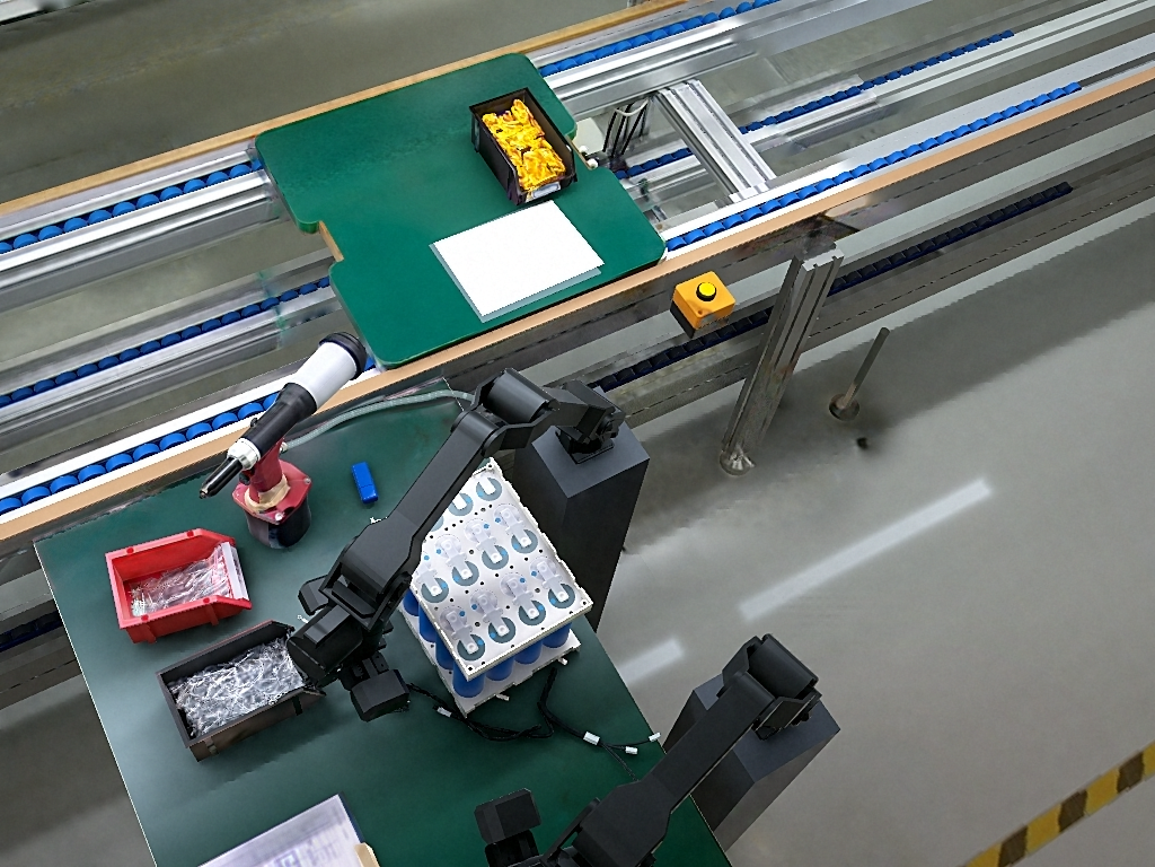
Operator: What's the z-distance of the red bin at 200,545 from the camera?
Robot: 1.58 m.
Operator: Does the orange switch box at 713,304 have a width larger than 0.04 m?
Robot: Yes.
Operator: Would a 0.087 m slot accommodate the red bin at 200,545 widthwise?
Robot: No.
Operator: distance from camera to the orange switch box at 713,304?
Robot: 1.88 m.
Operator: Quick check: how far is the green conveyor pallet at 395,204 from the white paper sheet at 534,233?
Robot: 0.22 m.
